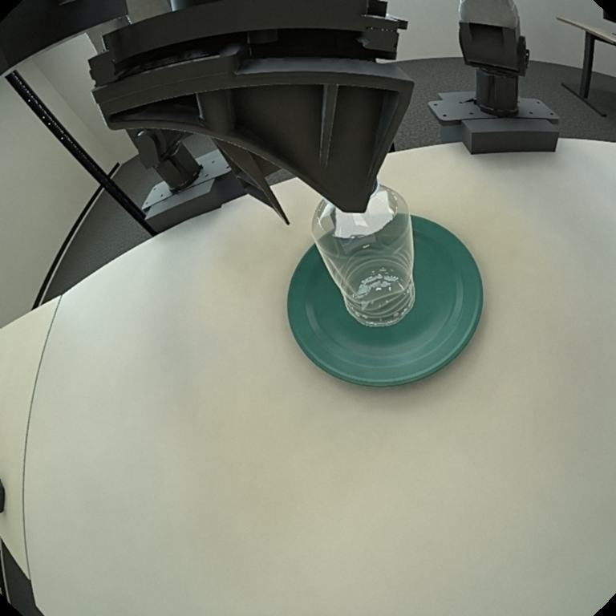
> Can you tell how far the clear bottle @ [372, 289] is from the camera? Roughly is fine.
The distance from the camera to the clear bottle @ [372, 289] is 18 cm.
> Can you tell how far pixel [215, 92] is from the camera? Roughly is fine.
The distance from the camera to pixel [215, 92] is 7 cm.
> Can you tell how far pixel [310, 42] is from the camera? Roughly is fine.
The distance from the camera to pixel [310, 42] is 7 cm.
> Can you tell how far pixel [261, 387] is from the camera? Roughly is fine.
The distance from the camera to pixel [261, 387] is 25 cm.
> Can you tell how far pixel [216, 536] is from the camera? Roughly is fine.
The distance from the camera to pixel [216, 536] is 19 cm.
